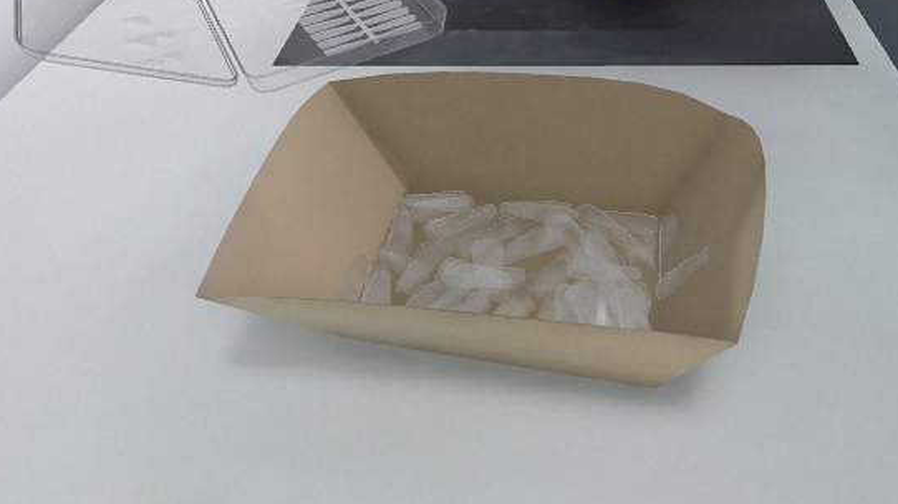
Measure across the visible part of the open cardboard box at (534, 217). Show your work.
Actual span ≈ 17.5 cm
Edges: (256, 173), (760, 254)
Apparent span = sqrt((760 - 256)^2 + (254 - 173)^2) = 510 px
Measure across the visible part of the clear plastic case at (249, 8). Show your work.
Actual span ≈ 23.3 cm
Edges: (13, 10), (447, 8)
Apparent span = sqrt((447 - 13)^2 + (10 - 8)^2) = 434 px
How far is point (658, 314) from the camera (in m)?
0.236
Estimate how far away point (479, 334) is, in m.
0.204
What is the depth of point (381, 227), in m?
0.273
